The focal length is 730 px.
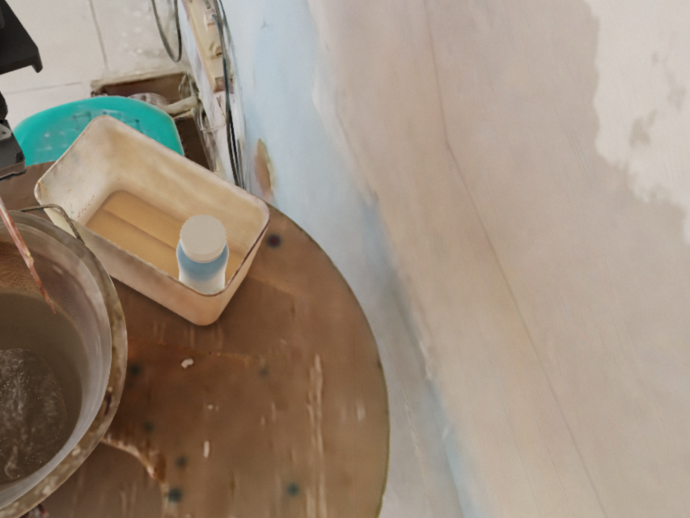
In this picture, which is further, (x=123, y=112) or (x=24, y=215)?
(x=123, y=112)

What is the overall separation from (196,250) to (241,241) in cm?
13.5

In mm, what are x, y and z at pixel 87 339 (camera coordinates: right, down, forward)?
(-235, 73, 669)

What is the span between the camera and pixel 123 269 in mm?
726

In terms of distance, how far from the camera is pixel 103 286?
0.63m

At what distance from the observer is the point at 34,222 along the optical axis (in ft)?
2.09

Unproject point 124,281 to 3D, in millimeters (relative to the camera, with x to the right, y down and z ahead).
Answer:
(-233, 23, 773)

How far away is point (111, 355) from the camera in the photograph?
0.61 meters

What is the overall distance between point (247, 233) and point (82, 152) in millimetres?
180

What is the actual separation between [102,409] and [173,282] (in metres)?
0.14

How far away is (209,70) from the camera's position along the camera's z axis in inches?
54.49

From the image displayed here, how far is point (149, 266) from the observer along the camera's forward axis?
666 millimetres

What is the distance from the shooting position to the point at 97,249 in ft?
2.33

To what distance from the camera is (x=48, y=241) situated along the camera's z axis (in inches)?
25.36

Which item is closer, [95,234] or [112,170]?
[95,234]

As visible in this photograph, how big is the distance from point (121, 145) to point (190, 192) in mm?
83

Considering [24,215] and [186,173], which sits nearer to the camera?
[24,215]
